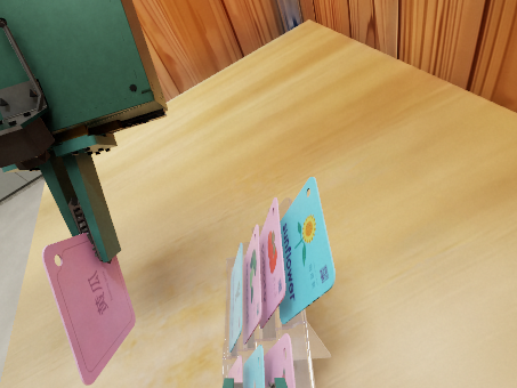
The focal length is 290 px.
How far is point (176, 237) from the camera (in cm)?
41.1
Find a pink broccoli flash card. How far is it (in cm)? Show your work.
Location: (251, 280)
Edge pixels: (252, 237), (252, 335)
Span in the image = 335 - 237 = 98 px
Real span ≈ 8.1 cm
Distance = focal length × real span / span in the image = 290 × 8.1 / 98 = 24.0 cm
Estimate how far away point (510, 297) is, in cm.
23.6
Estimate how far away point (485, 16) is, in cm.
31.2
